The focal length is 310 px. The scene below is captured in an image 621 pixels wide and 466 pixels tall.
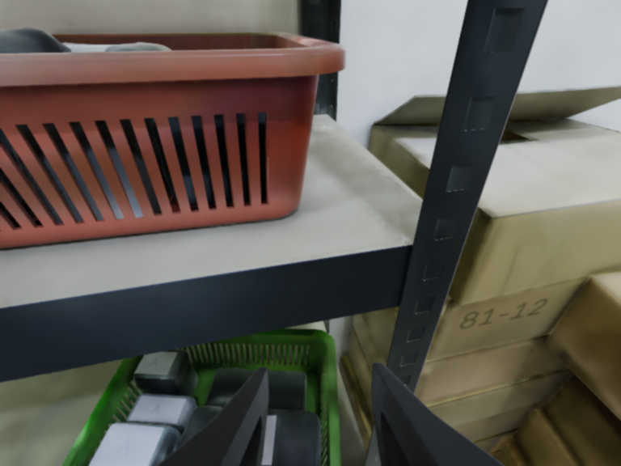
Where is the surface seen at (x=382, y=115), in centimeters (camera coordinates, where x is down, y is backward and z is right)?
(-17.0, -44.1, 10.4)

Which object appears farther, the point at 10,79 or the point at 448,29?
the point at 448,29

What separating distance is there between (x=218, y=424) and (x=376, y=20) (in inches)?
17.35

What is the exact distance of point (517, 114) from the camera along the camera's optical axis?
0.458 m

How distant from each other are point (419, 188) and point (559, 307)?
8.96 inches

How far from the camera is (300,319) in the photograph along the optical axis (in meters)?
0.185

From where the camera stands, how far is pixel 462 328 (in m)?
0.350

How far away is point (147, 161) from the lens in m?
0.152

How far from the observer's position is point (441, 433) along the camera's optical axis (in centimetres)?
6.4

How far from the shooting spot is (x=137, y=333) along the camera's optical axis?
16.2 centimetres

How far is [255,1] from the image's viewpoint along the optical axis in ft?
1.106

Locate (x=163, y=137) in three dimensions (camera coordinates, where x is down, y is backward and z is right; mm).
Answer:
(-46, -146, -70)

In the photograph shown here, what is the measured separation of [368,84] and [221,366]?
0.528 m

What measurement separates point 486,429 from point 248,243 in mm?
640

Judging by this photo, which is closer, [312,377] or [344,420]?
[344,420]

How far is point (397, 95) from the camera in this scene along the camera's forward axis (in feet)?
1.412

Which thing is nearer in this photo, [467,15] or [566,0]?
[467,15]

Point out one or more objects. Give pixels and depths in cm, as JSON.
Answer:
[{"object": "red plastic basket", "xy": [229, 89], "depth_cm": 13.7}]
